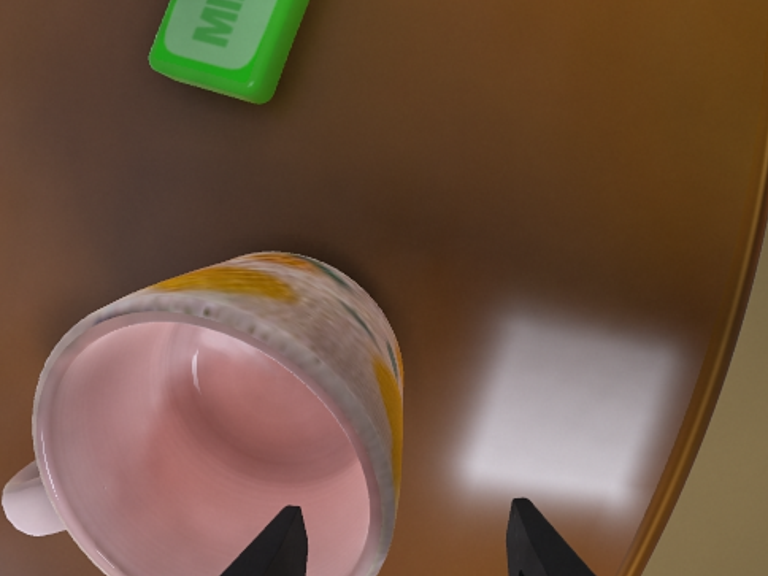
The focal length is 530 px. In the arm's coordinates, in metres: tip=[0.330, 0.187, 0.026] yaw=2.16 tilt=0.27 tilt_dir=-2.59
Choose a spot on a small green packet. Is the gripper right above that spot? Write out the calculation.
Small green packet: at (232, 8)
Going straight down, the gripper lands at: (408, 372)
Gap right in the picture ≈ -0.062 m
Gap up in the picture ≈ 0.134 m
Picture right, in the arm's axes = (cos(yaw), sin(yaw)) = (cos(2.16), sin(2.16)) = (-0.556, 0.831)
Picture up, in the arm's axes = (-sin(yaw), cos(yaw)) = (-0.831, -0.556)
Move = gap right × picture right + gap up × picture up = -0.062 × (-0.556, 0.831) + 0.134 × (-0.831, -0.556) = (-0.077, -0.126) m
New position = tip + move = (0.330, 0.187) + (-0.077, -0.126) = (0.253, 0.061) m
Length of the move = √((-0.077)² + (-0.126)²) = 0.148 m
Lined up (within 0.02 m)? 0.148 ≥ 0.02, so no
